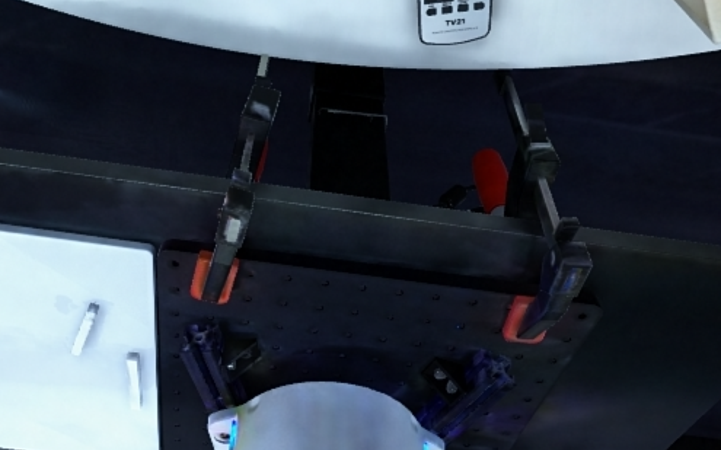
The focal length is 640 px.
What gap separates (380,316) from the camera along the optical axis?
455 mm

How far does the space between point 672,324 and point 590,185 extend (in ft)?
3.602

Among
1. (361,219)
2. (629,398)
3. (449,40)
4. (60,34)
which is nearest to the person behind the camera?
(361,219)

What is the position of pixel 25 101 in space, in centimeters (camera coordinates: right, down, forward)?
(-73.6, -27.2, 134.8)

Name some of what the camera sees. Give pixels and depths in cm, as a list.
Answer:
- white rectangular slab (41, 306): 44.8 cm

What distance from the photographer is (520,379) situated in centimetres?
50.4

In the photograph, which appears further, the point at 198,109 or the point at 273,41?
the point at 198,109

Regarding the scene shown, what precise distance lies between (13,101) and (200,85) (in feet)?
1.385

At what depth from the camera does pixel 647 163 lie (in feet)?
4.897

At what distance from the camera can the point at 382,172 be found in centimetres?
56.9

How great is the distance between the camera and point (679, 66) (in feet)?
4.402

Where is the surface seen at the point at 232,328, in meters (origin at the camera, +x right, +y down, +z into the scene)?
(-0.095, 0.076, 0.463)

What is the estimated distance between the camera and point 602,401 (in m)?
0.548

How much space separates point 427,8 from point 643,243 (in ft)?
0.690

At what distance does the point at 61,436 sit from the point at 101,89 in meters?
0.950

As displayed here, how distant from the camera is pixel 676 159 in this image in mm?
1487

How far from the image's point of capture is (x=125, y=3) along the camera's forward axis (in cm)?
46.2

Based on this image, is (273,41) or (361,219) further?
(273,41)
